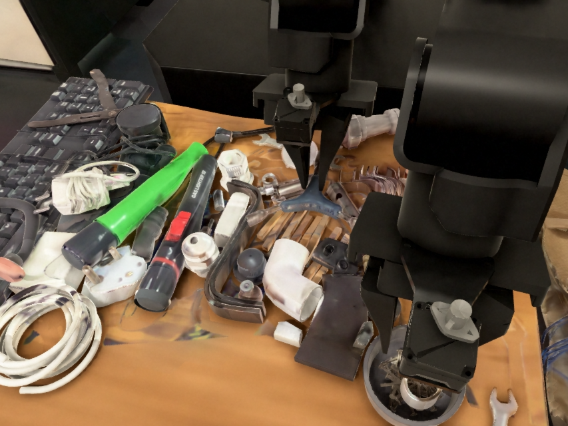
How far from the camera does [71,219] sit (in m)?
0.454

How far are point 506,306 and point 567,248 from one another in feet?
1.308

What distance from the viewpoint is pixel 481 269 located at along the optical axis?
0.208 metres

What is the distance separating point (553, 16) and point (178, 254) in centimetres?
33.9

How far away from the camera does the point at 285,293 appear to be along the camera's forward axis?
369 millimetres

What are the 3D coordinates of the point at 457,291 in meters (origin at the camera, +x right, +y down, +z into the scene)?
(0.079, 0.036, 0.193)

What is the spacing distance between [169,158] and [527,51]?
15.09 inches

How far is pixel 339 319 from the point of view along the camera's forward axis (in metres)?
0.372

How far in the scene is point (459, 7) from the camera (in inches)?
7.86

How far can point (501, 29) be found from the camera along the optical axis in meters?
0.182

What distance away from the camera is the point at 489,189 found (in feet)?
0.621

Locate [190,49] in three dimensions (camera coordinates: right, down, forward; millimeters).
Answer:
(-146, -257, 688)

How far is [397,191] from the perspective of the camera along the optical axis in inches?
18.34

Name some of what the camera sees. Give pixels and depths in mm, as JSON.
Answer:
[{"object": "white charger cable", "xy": [70, 194], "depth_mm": 439}, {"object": "green flashlight", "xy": [91, 238], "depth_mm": 409}, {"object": "black gas lighter", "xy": [159, 278], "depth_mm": 395}]

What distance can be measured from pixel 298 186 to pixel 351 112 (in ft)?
0.351

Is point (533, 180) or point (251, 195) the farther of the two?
point (251, 195)

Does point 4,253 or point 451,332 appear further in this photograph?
point 4,253
